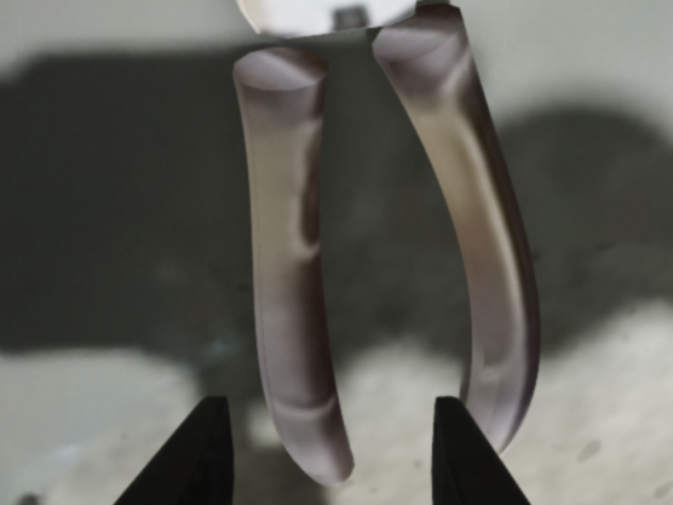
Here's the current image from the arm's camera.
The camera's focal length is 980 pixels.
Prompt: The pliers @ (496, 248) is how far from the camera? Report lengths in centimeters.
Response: 20.6

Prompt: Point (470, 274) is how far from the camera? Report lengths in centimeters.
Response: 21.5

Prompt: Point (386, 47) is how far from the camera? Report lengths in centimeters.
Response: 18.2

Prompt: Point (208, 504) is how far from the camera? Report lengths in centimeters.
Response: 11.4

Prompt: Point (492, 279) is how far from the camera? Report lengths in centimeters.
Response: 21.1

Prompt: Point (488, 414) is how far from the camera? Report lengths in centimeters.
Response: 23.8

